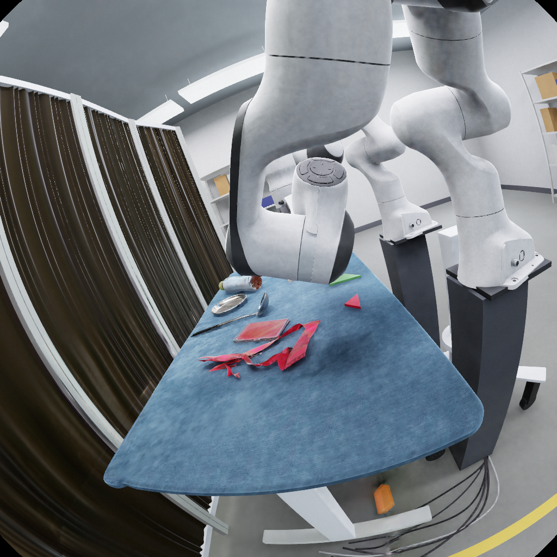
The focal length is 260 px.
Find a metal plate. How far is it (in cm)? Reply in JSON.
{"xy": [227, 305], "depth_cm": 91.1}
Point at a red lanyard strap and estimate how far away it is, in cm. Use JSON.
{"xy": [285, 355], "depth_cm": 47.8}
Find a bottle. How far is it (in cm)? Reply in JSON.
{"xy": [253, 285], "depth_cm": 92.6}
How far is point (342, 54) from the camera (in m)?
0.130
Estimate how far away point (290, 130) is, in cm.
19.6
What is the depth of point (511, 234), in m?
0.348
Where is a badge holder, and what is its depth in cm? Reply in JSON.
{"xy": [251, 330], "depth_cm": 63.6}
